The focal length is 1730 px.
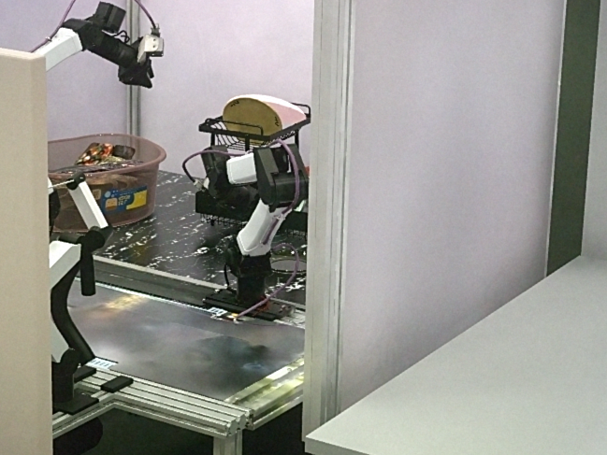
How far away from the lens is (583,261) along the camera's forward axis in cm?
420.8

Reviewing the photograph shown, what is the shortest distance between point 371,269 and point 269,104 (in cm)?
94.4

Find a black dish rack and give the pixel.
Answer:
[207, 127]

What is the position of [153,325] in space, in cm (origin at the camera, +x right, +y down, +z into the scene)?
(-31.7, 20.8, 366.7)

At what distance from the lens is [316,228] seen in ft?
10.72

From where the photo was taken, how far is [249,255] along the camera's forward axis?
3724 millimetres

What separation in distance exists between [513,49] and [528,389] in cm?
87.7

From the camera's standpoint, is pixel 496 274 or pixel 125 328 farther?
pixel 496 274

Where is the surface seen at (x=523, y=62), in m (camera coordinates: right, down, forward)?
(0.505, -0.380, 3.982)

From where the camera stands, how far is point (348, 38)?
322.8 centimetres

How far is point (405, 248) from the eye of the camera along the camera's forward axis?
11.916ft

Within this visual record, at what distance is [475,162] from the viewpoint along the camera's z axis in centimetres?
385.7

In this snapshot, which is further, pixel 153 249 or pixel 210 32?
pixel 210 32

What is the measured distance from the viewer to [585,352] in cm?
362.6

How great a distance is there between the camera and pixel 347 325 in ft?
11.38

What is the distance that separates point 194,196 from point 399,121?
1215 mm

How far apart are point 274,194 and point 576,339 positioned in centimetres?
72.9

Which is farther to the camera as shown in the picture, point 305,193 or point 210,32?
point 210,32
